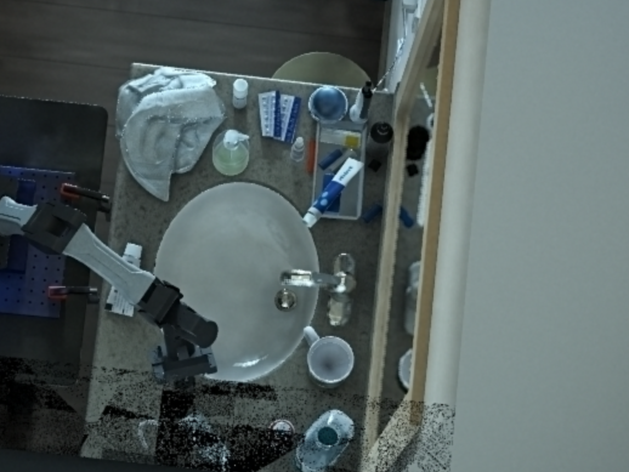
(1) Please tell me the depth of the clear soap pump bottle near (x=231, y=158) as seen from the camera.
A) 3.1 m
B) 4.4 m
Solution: B
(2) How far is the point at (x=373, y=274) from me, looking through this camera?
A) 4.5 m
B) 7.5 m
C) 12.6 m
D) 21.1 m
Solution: A
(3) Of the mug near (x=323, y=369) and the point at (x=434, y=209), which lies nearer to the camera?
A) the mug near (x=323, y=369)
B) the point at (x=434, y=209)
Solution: B
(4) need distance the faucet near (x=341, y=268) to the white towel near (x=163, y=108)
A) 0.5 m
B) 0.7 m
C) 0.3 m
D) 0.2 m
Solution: A
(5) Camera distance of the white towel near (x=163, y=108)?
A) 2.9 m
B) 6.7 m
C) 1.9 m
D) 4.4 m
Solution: D
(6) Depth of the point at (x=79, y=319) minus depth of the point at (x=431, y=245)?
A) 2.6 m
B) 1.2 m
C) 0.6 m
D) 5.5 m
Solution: B
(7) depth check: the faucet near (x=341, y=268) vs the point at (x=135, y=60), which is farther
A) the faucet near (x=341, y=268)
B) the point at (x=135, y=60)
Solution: B
